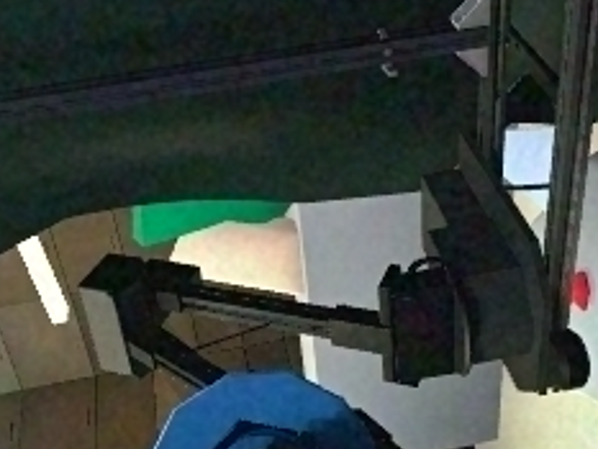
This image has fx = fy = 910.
Less than 40 cm from the camera: is that where the surface at 388,106 is? Reply YES or NO.
NO
Less than 100 cm from the camera: is that where the surface at 291,96 is? Reply YES or NO.
YES
Less than 30 cm from the camera: is that where the surface at 137,8 is? Reply YES or NO.
NO
Less than 56 cm from the camera: is that where the surface at 404,375 is? Reply YES or NO.
NO
Less than 40 cm from the camera: is that where the surface at 114,57 is? Reply YES or NO.
NO
